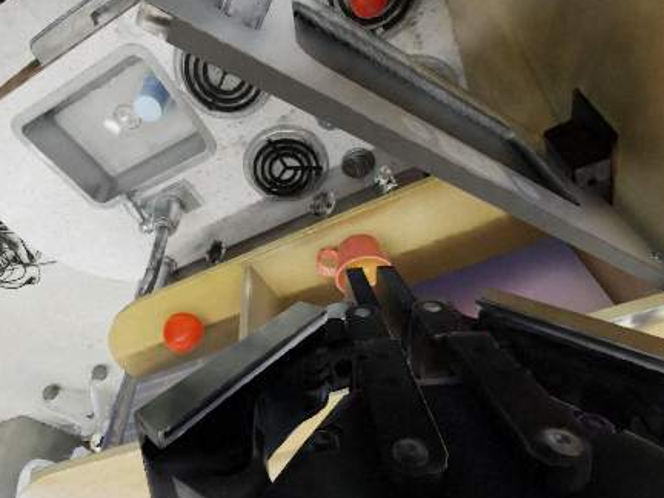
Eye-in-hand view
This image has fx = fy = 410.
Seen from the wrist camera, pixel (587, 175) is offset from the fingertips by 17 centimeters right.
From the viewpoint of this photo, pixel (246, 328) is 38 centimeters away.
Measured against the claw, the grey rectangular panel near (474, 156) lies right.
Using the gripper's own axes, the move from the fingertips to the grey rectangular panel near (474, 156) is 6 centimeters right, 5 centimeters up and 5 centimeters forward.
